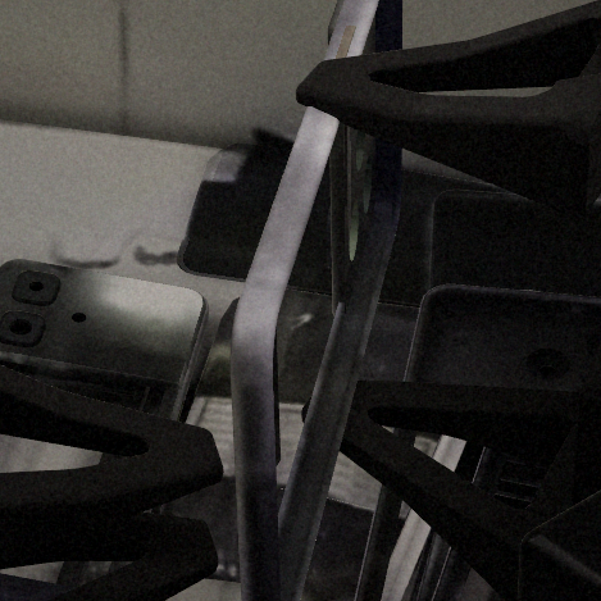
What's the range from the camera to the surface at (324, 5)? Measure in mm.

879

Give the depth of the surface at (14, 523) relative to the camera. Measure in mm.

432

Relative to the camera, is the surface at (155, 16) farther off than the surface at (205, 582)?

yes

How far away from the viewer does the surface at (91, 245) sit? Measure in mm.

887

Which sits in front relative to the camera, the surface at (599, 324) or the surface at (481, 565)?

surface at (481, 565)

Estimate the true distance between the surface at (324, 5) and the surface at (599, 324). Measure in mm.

197

